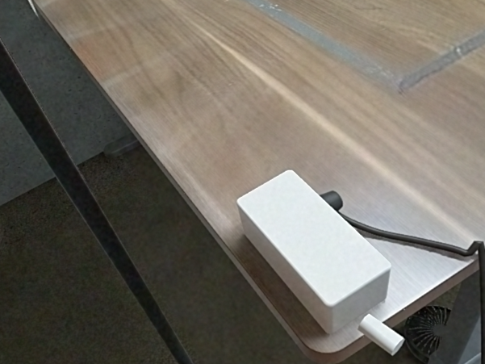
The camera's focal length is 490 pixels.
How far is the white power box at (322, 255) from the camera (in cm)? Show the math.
True size ≈ 14.1 cm
Edge pixels: (268, 181), (364, 313)
Apparent size = sqrt((364 - 268)^2 + (313 - 181)^2) = 163 px
Depth = focal length * true size / apparent size = 490 * 14.1 / 163 = 42.4 cm
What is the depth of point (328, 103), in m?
0.574
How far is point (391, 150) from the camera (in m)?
0.510
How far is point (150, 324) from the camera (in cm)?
143.9
